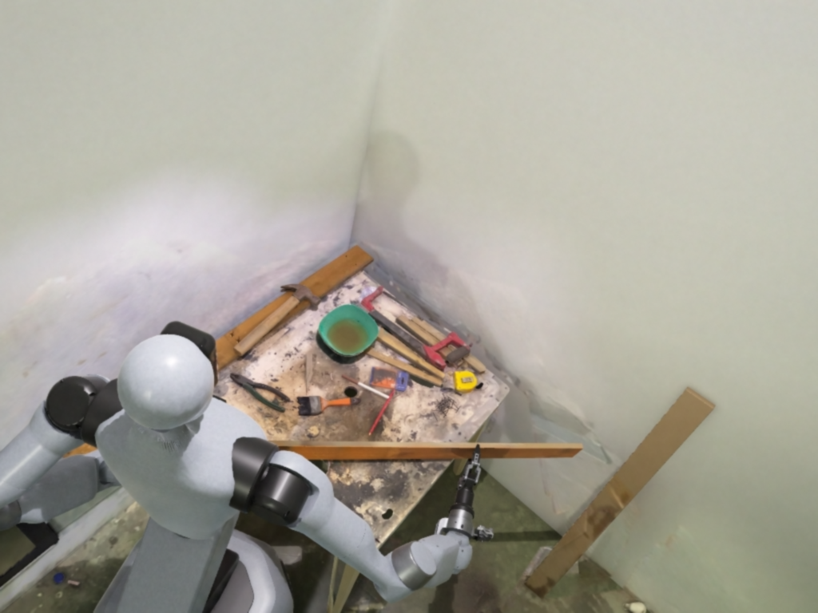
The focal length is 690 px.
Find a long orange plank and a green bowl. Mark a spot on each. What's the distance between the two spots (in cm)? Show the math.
Long orange plank: pixel (324, 275), depth ≈ 223.1 cm
Green bowl: pixel (339, 335), depth ≈ 213.2 cm
Gap across the image ≈ 19.9 cm
Depth gap = 223.1 − 213.2 = 9.9 cm
Distance = √(gap across the image² + depth gap²) = √(19.9² + 9.9²) = 22.2 cm
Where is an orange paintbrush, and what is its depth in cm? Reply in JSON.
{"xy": [307, 407], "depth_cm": 198.0}
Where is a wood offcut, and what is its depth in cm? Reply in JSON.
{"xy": [409, 326], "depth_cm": 219.1}
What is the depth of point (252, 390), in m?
1.967
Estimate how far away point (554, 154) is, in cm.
163.4
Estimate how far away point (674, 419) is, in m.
1.813
